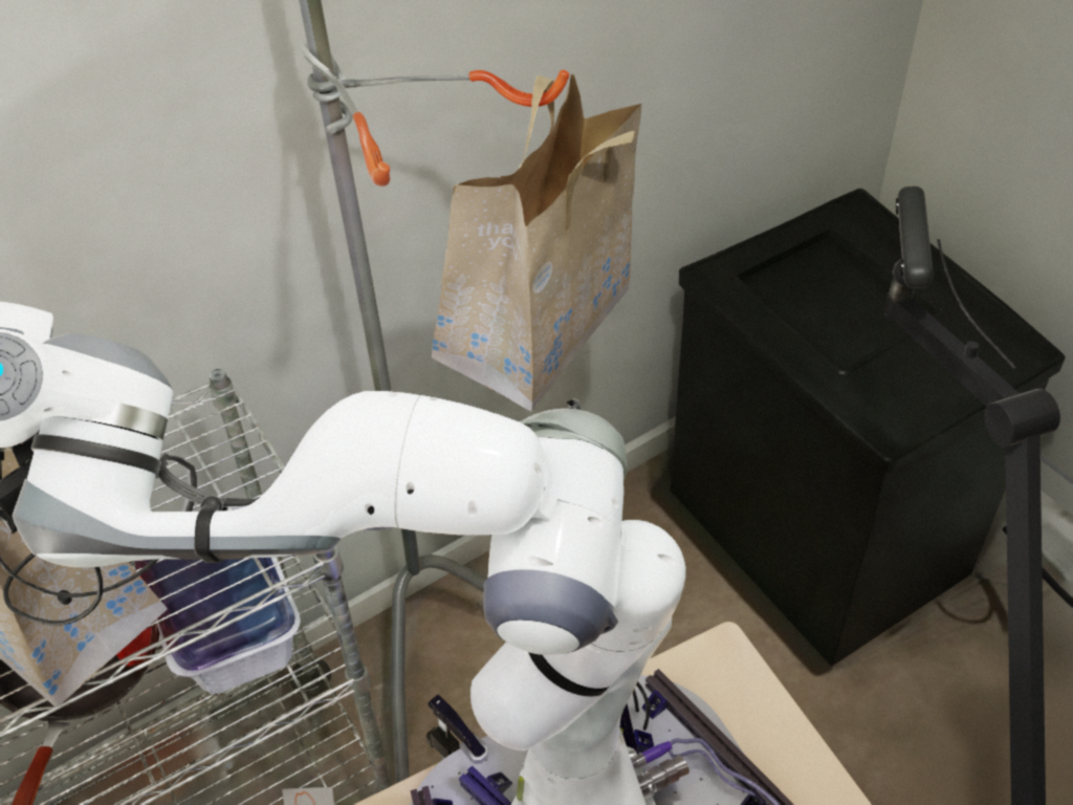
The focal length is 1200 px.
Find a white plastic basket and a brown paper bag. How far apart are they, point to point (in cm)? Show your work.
White plastic basket: at (250, 659), depth ≈ 175.3 cm
Brown paper bag: at (496, 323), depth ≈ 167.6 cm
Offset across the image ≈ 60.4 cm
Depth offset = 175.3 - 167.6 = 7.7 cm
Straight-line distance = sqrt(offset across the image^2 + depth offset^2) = sqrt(60.4^2 + 7.7^2) = 60.9 cm
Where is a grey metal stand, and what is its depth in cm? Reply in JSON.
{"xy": [318, 82], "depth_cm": 158.7}
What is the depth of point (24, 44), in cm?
148.5
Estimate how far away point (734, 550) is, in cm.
271.6
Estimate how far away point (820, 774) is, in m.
1.61
